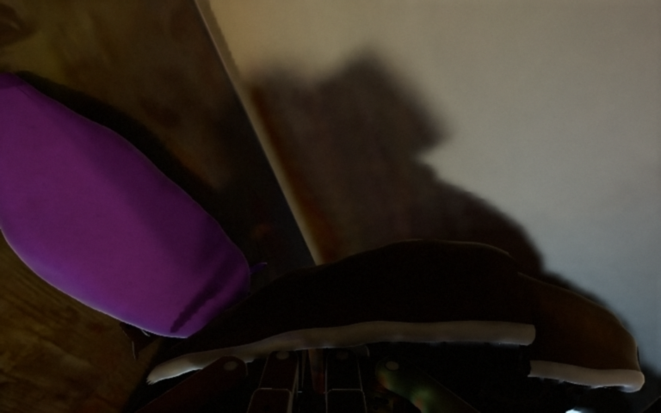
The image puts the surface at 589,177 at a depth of 17.4 centimetres.
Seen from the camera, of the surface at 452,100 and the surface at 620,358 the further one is the surface at 452,100.
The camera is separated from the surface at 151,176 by 20.1 centimetres.
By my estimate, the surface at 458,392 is 41.6 centimetres from the camera.
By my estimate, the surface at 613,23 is 13.1 centimetres from the camera.
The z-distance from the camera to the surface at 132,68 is 20.8 centimetres.
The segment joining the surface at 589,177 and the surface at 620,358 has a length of 8.6 centimetres.
